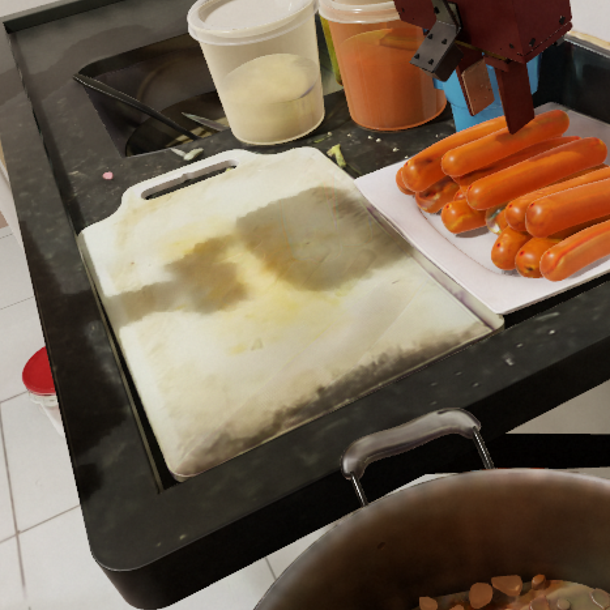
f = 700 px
Input: What's the as-the-crow-flies distance from the spot at (106, 15) to the orange sausage at (472, 152)?
Output: 93.7 cm
Input: What's the range from the camera to the orange sausage at (472, 152)?
Output: 53.9 cm
Input: how much further is the spot at (17, 589) than the spot at (157, 303) from the cam
Output: 103.5 cm
Input: closest to cam between the spot at (379, 436) and the spot at (106, 15)?
Output: The spot at (379, 436)
Input: Say the depth of the spot at (536, 187).
Output: 53.6 cm
Input: Guess how far the spot at (200, 568) is from the lens.
Output: 38.7 cm
Input: Camera-to-spot at (490, 568) range?
Output: 36.3 cm
Input: Calculate the distance from the spot at (17, 589) to the spot at (379, 436).
Output: 152.7 cm
